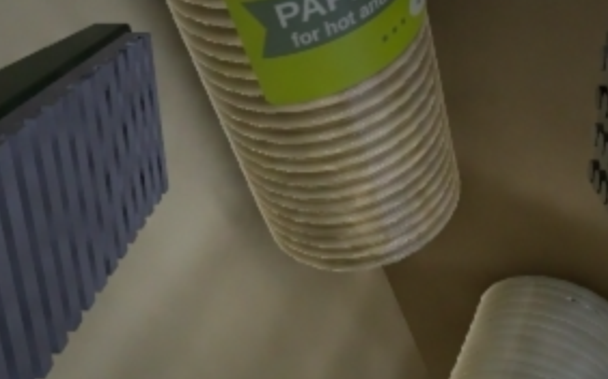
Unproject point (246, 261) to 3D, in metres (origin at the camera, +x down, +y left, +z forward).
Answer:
(0.020, 0.015, 0.234)

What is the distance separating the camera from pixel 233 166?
22.7 cm

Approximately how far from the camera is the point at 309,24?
163 mm

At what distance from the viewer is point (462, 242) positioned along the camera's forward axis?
26.8cm

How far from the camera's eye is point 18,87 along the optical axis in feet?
0.283

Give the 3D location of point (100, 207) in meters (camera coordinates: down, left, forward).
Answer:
(0.002, 0.022, 0.095)

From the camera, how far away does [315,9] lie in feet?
0.528

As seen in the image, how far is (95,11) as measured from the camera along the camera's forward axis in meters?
0.186

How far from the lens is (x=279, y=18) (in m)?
0.161

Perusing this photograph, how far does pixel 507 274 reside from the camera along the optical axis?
269mm

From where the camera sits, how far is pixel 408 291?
0.303 m

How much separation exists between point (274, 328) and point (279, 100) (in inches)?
3.67

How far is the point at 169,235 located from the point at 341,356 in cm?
9.5

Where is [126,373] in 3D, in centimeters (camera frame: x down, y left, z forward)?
(4.3, 4.1, 20.0)
